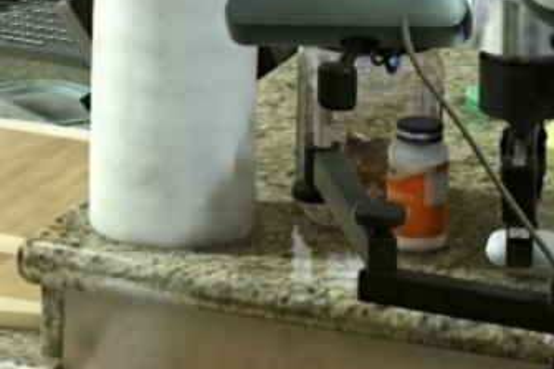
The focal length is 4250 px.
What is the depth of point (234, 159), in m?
3.496
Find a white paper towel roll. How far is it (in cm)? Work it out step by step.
Position in the image: (143, 115)
Opposite edges: (92, 63), (257, 66)
Size in the image = √((257 − 92)² + (66 − 63)²) = 165 px
Actual size ≈ 13.5 cm
Distance = focal length × actual size ÷ size in the image = 4250 × 13.5 ÷ 165 = 347.7 cm
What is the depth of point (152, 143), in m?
3.465
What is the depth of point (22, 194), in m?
3.890
